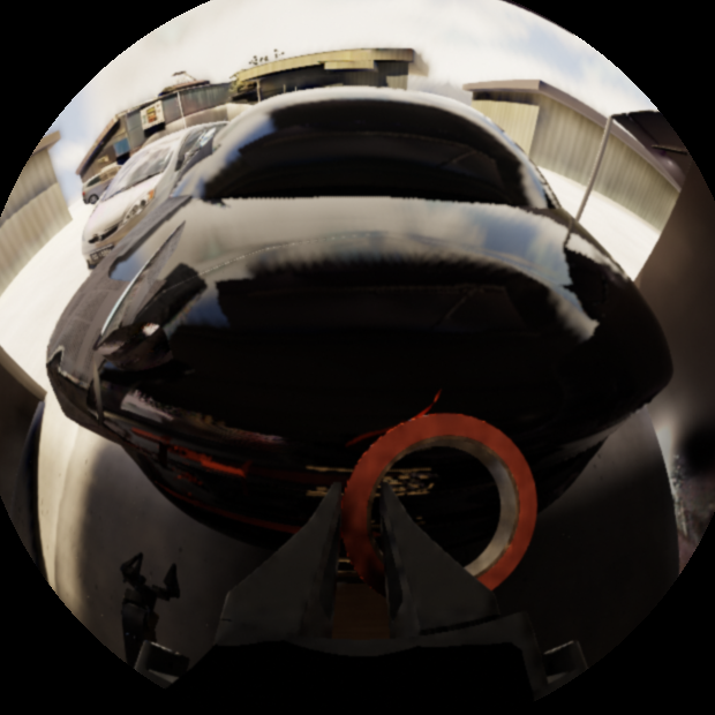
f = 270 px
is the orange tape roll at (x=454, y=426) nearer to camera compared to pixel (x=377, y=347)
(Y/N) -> Y.
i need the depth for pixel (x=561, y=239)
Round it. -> 16 inches.
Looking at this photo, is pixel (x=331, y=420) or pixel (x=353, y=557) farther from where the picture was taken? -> Pixel (x=331, y=420).
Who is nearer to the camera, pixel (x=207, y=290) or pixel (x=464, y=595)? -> Pixel (x=464, y=595).
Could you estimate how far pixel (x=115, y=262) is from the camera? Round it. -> 13 inches.
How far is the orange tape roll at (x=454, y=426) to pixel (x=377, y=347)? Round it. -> 4 inches.
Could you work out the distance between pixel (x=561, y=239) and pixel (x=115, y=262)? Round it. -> 35 inches.
